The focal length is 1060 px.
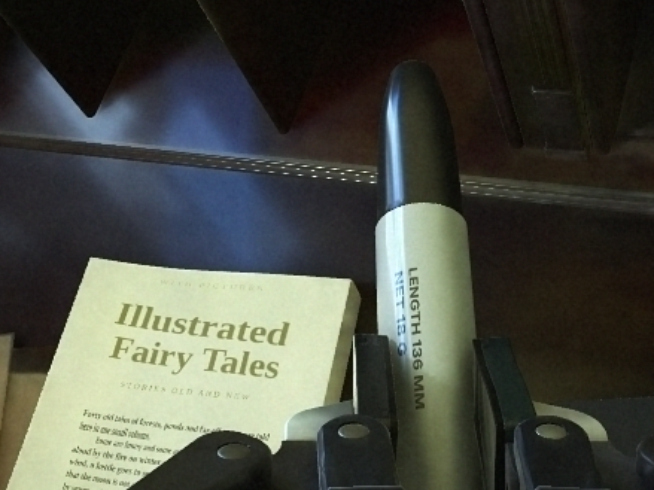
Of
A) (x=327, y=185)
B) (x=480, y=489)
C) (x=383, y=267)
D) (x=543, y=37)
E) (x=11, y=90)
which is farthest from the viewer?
(x=11, y=90)

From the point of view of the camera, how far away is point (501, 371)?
19.6cm

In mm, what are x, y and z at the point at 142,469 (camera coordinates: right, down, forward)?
(-75, 91, 434)

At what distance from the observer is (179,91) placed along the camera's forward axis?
1.848 ft

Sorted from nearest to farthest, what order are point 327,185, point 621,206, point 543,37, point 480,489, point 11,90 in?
point 480,489
point 543,37
point 621,206
point 327,185
point 11,90

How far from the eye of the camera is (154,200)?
0.536 meters

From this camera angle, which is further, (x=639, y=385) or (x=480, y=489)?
(x=639, y=385)

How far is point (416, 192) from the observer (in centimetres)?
22.9

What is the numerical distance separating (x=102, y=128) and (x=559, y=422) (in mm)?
435

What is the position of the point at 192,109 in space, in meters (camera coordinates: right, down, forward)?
(-0.070, -0.071, 0.554)

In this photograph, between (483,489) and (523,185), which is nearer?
(483,489)

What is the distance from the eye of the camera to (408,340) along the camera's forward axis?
0.208 metres

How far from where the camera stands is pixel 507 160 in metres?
0.476

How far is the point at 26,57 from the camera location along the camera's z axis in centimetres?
61.7

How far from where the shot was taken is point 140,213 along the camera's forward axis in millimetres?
534

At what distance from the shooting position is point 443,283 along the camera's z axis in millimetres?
215

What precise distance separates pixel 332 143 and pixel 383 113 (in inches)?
10.34

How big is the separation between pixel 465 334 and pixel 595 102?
0.803 feet

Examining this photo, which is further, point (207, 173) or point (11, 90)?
point (11, 90)

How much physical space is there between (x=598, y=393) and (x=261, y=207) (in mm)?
185

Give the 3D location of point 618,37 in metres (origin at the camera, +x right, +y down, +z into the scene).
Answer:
(0.125, -0.089, 0.449)

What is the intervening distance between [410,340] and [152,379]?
265mm

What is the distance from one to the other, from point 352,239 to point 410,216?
0.856 feet
